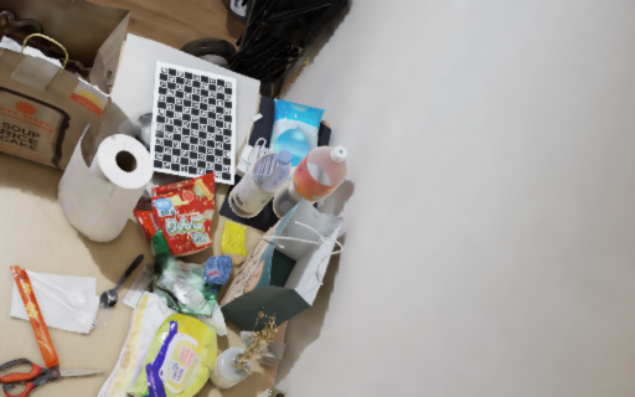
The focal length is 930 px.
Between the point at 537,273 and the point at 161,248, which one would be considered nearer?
the point at 537,273

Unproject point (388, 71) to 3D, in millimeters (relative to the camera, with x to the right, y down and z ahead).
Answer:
(159, -284, 2068)

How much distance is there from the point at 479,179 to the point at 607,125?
31.4 centimetres

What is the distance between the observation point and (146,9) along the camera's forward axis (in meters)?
3.158

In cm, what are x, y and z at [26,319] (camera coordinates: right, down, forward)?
(-57.9, 24.1, 184.5)

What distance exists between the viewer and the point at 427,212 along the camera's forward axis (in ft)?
5.163

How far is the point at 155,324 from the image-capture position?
192.1 centimetres

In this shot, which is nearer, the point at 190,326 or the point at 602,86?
the point at 602,86

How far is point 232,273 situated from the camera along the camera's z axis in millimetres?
2065

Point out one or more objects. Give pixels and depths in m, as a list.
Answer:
- scissors (58, 375): 1.824 m
- paper towel roll (83, 191): 1.814 m
- green pack (199, 295): 1.954 m
- checkerboard calibration board (185, 106): 2.149 m
- paper bag (288, 245): 2.054 m
- red snack bag (191, 200): 2.023 m

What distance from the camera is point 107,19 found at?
5.900ft

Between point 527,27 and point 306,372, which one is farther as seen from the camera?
point 306,372

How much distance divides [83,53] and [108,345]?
612mm

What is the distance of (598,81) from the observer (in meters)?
1.195

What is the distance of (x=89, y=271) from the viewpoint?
1939 millimetres

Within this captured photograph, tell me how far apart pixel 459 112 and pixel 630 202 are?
1.941 feet

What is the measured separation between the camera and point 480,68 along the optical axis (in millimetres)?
1577

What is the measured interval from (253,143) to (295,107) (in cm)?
14.4
